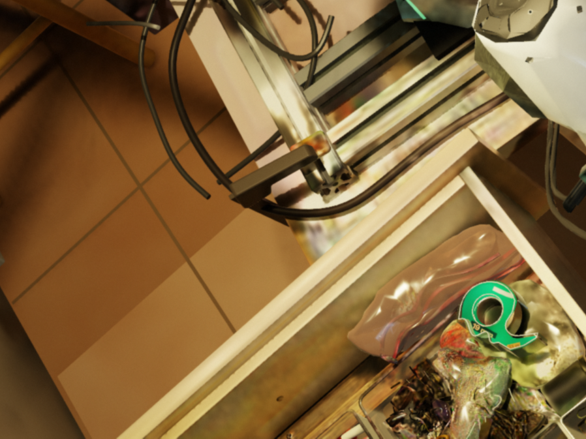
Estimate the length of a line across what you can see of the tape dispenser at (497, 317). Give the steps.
Actual size ≈ 8.7 cm
Endpoints: (469, 289), (533, 353)
Size in pixels = √((533 − 469)² + (353 − 289)²) = 91 px
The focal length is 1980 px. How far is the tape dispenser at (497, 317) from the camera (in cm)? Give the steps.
Distance = focal length × actual size ÷ size in pixels = 1980 × 8.7 ÷ 91 = 189.3 cm
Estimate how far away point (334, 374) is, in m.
1.968
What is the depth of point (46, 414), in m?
2.935
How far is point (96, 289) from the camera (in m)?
3.071
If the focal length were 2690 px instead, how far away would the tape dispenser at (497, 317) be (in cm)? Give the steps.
Distance = focal length × actual size ÷ size in pixels = 2690 × 8.7 ÷ 91 = 257.2 cm
